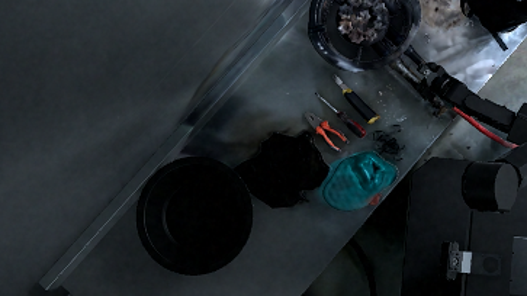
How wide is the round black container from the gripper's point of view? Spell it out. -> thirty-six centimetres
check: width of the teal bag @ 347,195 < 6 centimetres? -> no
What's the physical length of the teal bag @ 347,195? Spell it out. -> twenty-two centimetres
